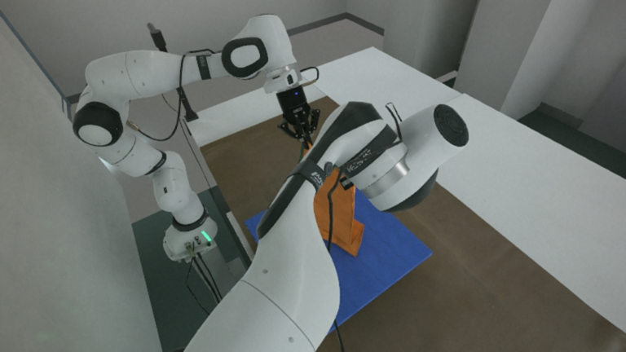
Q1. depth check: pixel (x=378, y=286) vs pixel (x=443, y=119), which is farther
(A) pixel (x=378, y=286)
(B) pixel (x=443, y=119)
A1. A

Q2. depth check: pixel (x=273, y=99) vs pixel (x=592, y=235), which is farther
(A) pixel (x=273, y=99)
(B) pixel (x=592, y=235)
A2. A

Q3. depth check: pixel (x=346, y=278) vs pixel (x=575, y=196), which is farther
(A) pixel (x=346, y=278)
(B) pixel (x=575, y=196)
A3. B

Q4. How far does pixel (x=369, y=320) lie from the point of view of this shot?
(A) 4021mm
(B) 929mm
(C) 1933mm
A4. B

